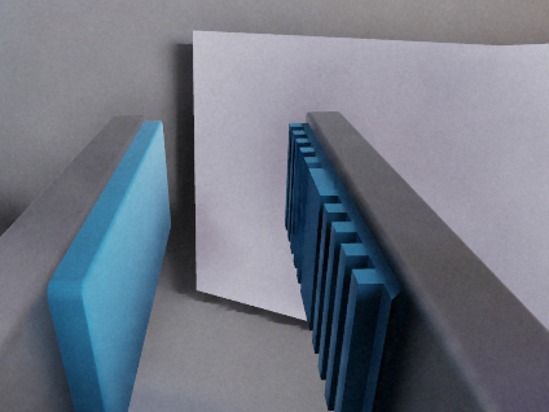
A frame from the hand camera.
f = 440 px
Tell me the distance between pixel column 268, row 281 and pixel column 531, row 303. In cm, please. Use a full sentence. The distance from pixel column 268, row 281 to pixel column 531, row 303 is 6.0 cm.
Camera-wise, pixel column 236, row 259 or pixel column 146, row 128, which is closer? Use a full sentence. Depth-wise, of pixel column 236, row 259 and pixel column 146, row 128, the nearer is pixel column 146, row 128.
Say the depth of pixel column 452, row 88. In cm, please. Use a full sentence. The distance from the camera to pixel column 452, row 88 is 10.2 cm.
how far away is pixel column 531, row 303 from the camera in this shot
In cm, please. Use a full sentence. Relative to the camera, pixel column 531, row 303 sits at a depth of 10.9 cm.
How far is pixel column 242, row 229 from me, looking through this camera? In cm, please. Use a full sentence. The image puts pixel column 242, row 229 at a depth of 10.0 cm.
Pixel column 383, row 47 is how far from the camera? In cm, please. Use a full sentence. Pixel column 383, row 47 appears at a camera distance of 9.9 cm.
